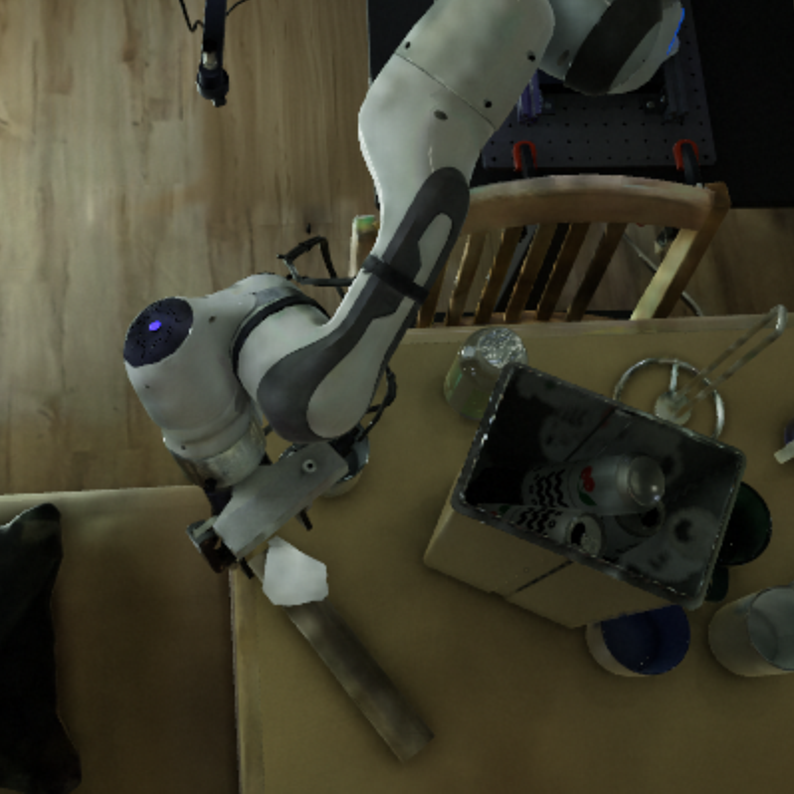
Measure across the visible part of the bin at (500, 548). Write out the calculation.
Physical size ≈ 22.7 cm
Opposite edges: (463, 461), (715, 562)
Size in the image = √((715 - 463)² + (562 - 461)²) = 271 px
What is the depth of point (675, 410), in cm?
132.2
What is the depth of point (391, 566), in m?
1.273
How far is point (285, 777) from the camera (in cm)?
120.0
